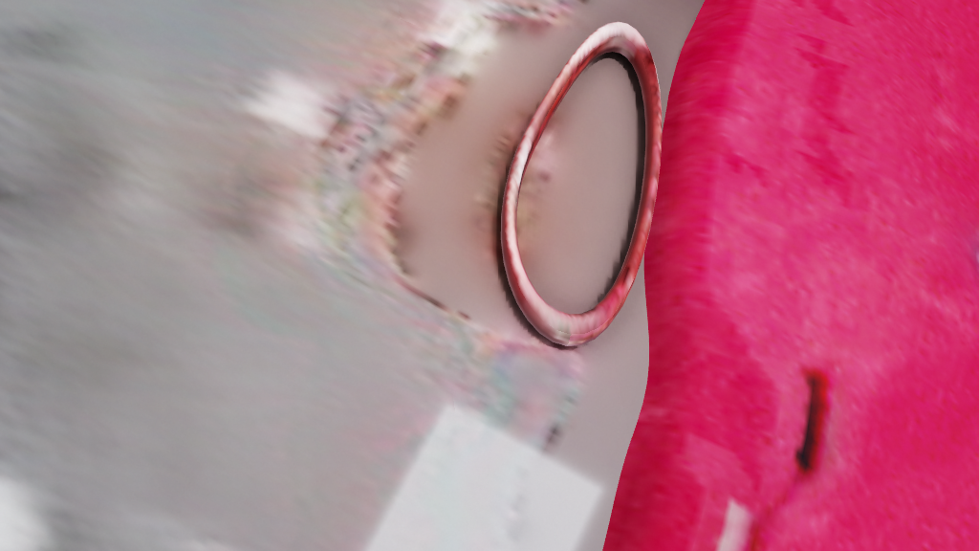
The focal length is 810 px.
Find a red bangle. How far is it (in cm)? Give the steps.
Position in the image: (592, 322)
Endpoints: (510, 167), (655, 196)
Size in the image = √((655 − 510)² + (196 − 167)²) = 148 px
True size ≈ 3.9 cm
Distance = focal length × true size / size in the image = 810 × 3.9 / 148 = 21.3 cm
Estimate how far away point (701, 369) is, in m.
0.199
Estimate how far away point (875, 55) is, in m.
0.225
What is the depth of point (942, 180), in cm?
21.8
